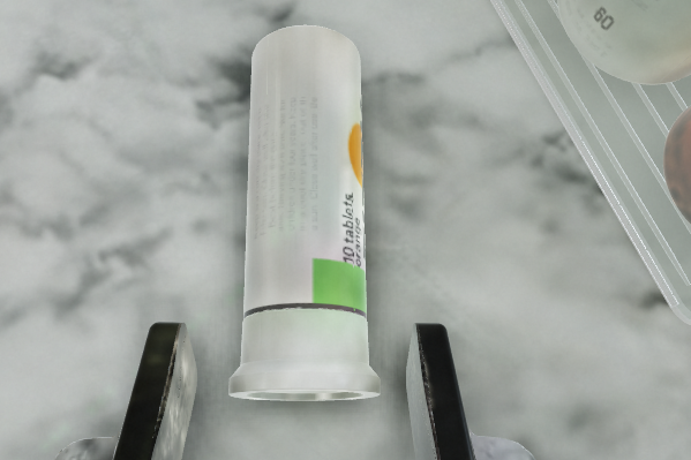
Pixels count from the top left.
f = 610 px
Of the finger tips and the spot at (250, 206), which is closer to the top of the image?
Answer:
The spot at (250, 206)
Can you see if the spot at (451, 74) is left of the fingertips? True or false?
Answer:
False
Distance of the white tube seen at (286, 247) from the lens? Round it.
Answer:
5 in
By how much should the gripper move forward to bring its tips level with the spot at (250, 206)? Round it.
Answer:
1 in
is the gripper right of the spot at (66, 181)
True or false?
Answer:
True
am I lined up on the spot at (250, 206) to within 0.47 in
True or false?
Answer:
False
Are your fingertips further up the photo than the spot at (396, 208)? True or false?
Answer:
False
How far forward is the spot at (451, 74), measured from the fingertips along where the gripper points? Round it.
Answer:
3 in
